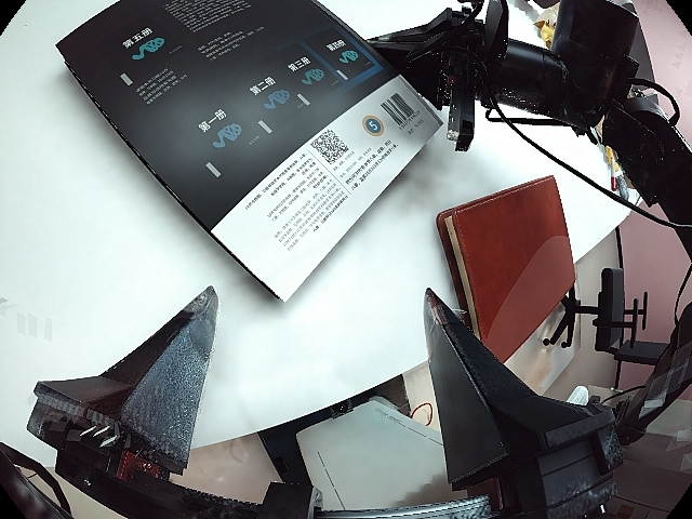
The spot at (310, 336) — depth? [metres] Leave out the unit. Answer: 0.168
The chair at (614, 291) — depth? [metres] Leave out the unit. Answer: 1.148
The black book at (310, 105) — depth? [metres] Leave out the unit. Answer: 0.150
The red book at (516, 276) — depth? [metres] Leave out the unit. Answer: 0.225
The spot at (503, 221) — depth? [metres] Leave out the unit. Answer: 0.219
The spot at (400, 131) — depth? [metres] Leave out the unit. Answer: 0.175
